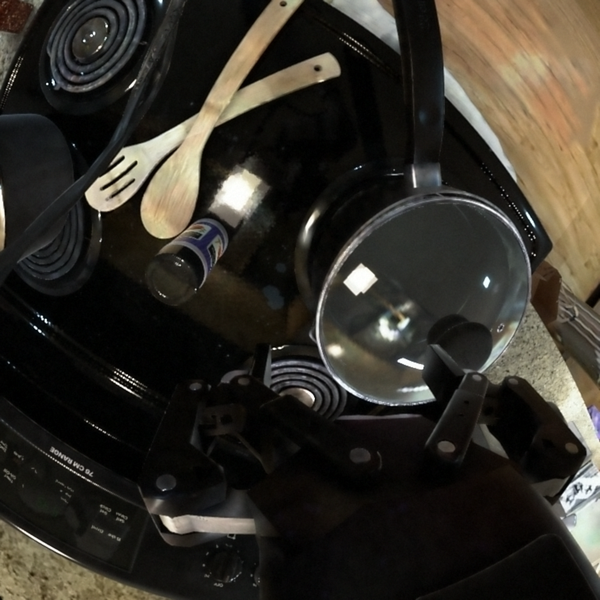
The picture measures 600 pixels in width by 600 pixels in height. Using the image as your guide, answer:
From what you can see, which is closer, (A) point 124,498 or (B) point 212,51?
(B) point 212,51

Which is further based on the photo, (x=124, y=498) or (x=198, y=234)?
(x=124, y=498)

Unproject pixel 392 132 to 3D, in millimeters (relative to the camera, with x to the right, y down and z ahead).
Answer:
(92, -167, 256)

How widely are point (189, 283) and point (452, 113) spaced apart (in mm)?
300

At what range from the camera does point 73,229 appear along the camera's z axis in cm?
28.3

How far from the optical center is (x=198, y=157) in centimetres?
25.4

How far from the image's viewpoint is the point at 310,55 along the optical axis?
21.9cm

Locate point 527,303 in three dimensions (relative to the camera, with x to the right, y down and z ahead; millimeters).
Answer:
(215, 3, 226)

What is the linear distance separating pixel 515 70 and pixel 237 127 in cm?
148.1

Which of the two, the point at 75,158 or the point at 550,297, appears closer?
the point at 75,158

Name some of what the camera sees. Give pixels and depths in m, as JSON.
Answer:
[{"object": "wooden spoon", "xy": [180, 176], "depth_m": 0.263}, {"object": "wooden slotted spatula", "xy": [176, 136], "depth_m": 0.247}, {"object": "stove burner coil", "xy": [90, 44], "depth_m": 0.180}, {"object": "purple bottle", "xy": [206, 243], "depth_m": 0.247}, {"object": "black saucepan", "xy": [419, 16], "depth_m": 0.121}]

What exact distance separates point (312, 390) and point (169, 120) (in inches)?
14.62

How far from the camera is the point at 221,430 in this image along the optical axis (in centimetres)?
10.8

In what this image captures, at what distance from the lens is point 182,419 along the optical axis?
0.282 ft

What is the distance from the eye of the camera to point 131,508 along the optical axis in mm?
271

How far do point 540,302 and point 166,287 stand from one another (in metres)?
1.556

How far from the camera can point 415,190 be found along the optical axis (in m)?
0.198

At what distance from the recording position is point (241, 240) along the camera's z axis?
30.9cm
